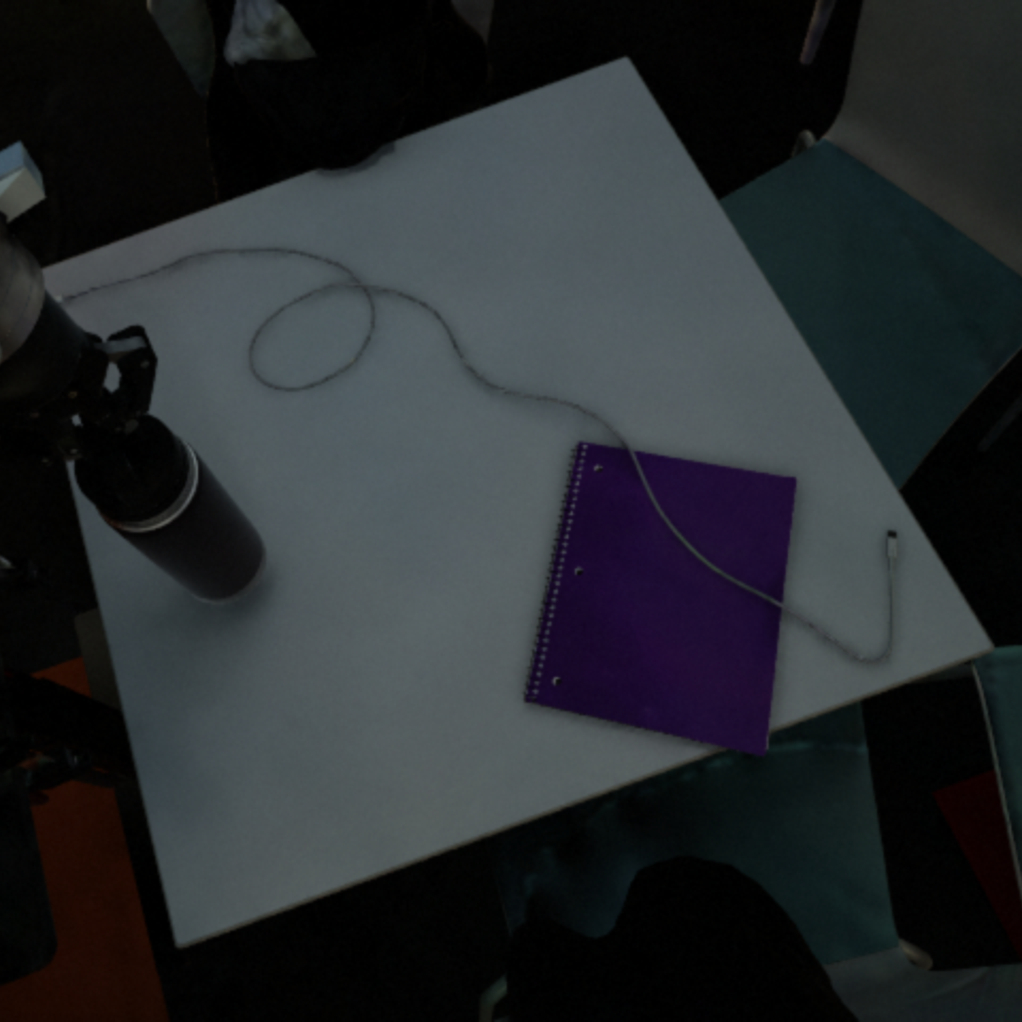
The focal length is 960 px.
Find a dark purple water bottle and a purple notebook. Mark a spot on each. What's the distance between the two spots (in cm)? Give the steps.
Dark purple water bottle: at (207, 558), depth ≈ 78.2 cm
Purple notebook: at (650, 667), depth ≈ 85.0 cm
Offset in the image plane ≈ 39.5 cm
Depth offset = 85.0 - 78.2 = 6.8 cm
Total distance = sqrt(offset in the image plane^2 + depth offset^2) = sqrt(39.5^2 + 6.8^2) = 40.1 cm
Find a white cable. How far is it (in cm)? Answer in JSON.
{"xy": [893, 535], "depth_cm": 87.0}
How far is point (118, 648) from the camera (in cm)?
93.6
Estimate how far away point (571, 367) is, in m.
0.982
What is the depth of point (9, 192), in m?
0.530
